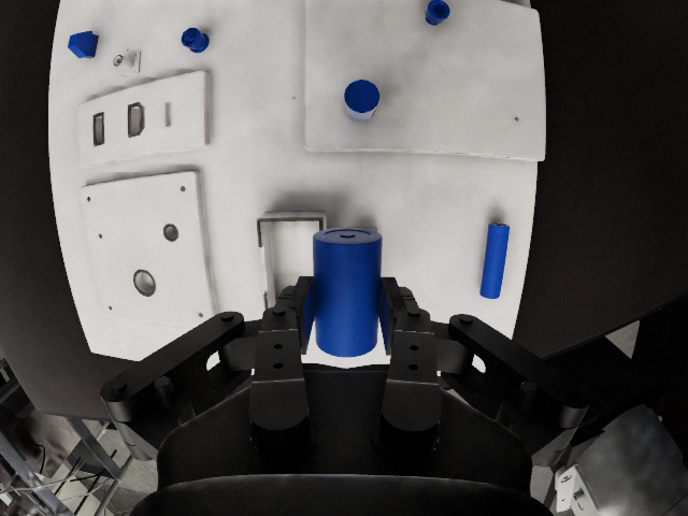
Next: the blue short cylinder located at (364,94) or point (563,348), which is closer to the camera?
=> blue short cylinder located at (364,94)
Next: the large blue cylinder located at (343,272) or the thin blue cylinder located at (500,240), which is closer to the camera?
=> large blue cylinder
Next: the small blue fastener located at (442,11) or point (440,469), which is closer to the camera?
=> point (440,469)
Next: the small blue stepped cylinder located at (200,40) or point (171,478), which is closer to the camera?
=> point (171,478)
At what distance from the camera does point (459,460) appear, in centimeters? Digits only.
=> 5.3
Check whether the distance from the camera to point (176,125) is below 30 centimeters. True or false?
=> True.
